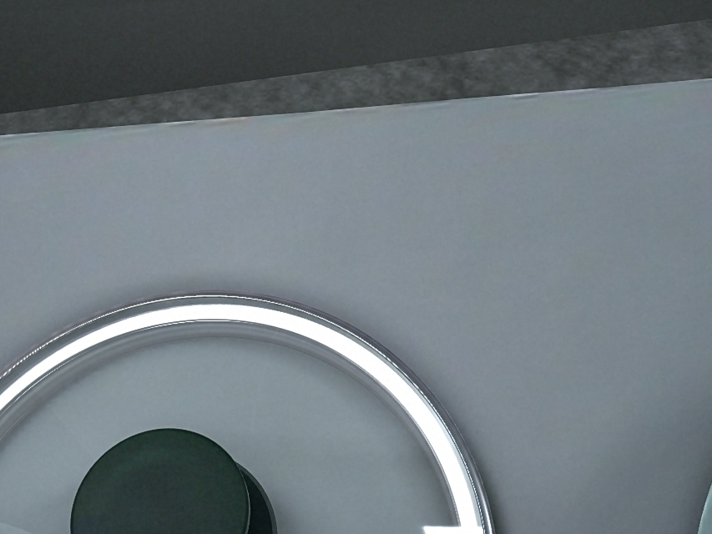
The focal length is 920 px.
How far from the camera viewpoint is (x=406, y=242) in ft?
1.244

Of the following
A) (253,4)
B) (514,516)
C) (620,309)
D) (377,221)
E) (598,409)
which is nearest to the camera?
(514,516)

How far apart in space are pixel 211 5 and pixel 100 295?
3.424ft

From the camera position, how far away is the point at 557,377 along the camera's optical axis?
0.346 metres

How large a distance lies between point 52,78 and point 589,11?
0.844 metres

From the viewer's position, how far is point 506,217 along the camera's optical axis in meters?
0.385

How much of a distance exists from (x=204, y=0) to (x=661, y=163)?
40.96 inches

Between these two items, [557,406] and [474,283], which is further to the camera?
[474,283]

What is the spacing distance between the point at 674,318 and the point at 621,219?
0.160 ft

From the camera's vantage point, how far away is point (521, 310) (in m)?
0.362

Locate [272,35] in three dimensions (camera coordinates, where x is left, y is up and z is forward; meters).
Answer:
(0.127, 0.352, 1.398)

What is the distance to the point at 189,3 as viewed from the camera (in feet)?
4.331

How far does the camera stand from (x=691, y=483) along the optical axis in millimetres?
324

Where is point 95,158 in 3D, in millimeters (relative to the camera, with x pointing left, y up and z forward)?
(115, 48, 405)

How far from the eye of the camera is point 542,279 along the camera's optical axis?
14.53 inches

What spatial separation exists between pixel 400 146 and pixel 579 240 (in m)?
0.088

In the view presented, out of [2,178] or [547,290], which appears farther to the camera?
[2,178]

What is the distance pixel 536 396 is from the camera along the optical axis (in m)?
0.342

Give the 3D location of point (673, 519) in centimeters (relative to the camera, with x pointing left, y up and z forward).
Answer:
(-10.8, -8.6, 31.8)

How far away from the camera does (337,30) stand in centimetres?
141.1

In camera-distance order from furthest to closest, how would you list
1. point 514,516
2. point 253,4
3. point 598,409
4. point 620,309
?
point 253,4
point 620,309
point 598,409
point 514,516

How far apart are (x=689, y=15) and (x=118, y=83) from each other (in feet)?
3.037

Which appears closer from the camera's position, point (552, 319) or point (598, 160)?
point (552, 319)
